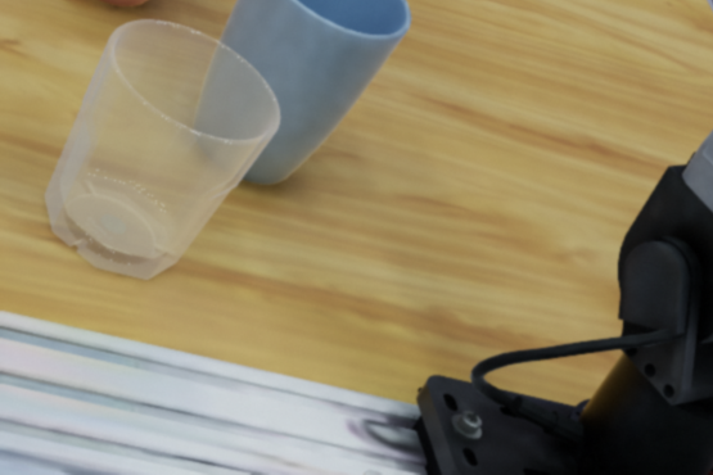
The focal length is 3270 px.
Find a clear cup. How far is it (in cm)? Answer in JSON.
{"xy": [192, 135], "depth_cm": 140.6}
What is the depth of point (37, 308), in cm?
141.1
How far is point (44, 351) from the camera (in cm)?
138.5
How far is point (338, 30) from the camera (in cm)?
150.7
